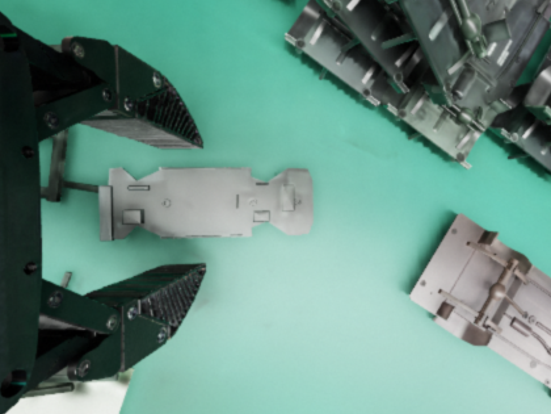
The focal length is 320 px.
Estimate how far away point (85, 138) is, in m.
0.196
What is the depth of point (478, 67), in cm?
21.4
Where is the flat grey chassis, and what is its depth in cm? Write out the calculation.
Position in the image: (287, 205)
Edge pixels: (98, 204), (313, 197)
Apparent span = √((313 − 98)² + (204 − 197)²) = 215 px
Real span ≈ 13.4 cm
Depth = focal length × real span / apparent span = 320 × 13.4 / 215 = 19.9 cm
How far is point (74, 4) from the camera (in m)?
0.194
